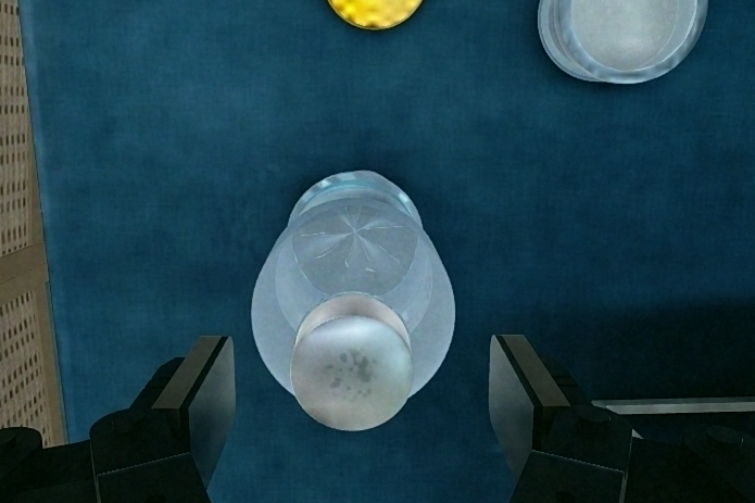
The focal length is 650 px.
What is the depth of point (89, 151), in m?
0.310
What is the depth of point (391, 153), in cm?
31.1
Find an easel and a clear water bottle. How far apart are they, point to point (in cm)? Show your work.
Easel: at (690, 402), depth ≈ 33.0 cm
Clear water bottle: at (382, 226), depth ≈ 18.6 cm
Offset in the image plane ≈ 18.7 cm
Depth offset = 33.0 − 18.6 = 14.4 cm
Distance = √(offset in the image plane² + depth offset²) = √(18.7² + 14.4²) = 23.6 cm
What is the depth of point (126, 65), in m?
0.303
